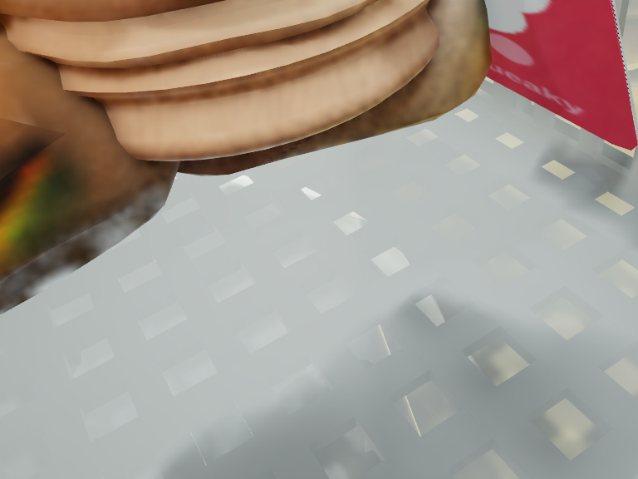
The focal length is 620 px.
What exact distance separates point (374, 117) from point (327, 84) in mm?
24

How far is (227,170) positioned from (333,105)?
0.031 meters

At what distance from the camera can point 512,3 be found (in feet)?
0.339

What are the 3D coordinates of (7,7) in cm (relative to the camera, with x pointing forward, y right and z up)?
(8.7, -4.4, 3.3)

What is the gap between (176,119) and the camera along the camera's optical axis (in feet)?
0.304

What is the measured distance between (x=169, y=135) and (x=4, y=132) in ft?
0.074

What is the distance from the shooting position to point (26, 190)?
0.087m

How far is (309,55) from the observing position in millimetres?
87

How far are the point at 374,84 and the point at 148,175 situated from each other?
0.040 metres

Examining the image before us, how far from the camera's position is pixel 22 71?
0.090 metres

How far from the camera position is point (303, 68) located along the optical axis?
9.1cm

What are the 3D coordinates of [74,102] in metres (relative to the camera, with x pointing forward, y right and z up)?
(0.092, -0.036, 0.020)

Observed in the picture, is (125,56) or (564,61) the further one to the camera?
(564,61)

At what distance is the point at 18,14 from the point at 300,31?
0.041m

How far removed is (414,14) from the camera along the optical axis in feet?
0.328

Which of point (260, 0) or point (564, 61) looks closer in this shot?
point (260, 0)

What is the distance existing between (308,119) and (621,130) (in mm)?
52

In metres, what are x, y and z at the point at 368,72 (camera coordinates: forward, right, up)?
(0.096, 0.008, 0.026)

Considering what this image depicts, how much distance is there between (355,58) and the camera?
94mm

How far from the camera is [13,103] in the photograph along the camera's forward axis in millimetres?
89

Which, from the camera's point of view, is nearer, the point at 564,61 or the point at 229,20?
the point at 229,20
